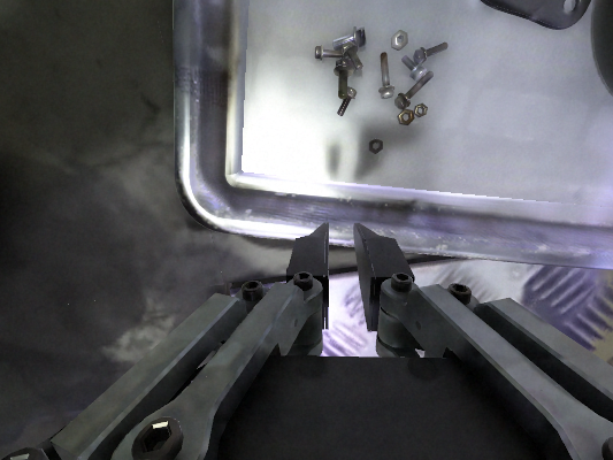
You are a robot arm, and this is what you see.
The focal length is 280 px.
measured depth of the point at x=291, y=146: 16.9 centimeters
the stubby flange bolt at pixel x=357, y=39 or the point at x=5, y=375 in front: the stubby flange bolt at pixel x=357, y=39
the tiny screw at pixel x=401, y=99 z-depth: 15.2 centimeters
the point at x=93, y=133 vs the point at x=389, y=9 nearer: the point at x=389, y=9
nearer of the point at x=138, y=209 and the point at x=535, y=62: the point at x=535, y=62
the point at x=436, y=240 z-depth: 15.8 centimeters
